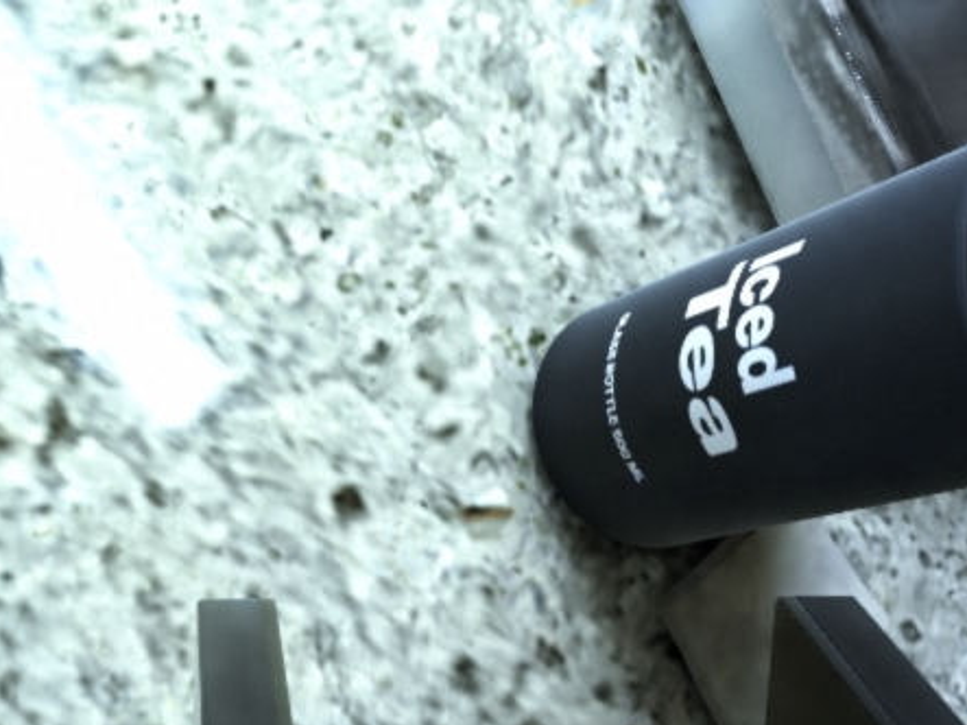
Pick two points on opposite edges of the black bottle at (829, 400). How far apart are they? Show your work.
Real span ≈ 6.7 cm
Edge pixels: (793, 220), (851, 510)
Span in the image = √((851 − 793)² + (510 − 220)²) = 296 px
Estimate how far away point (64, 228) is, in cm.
45.1
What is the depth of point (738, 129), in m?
0.52
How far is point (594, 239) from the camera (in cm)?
50.3
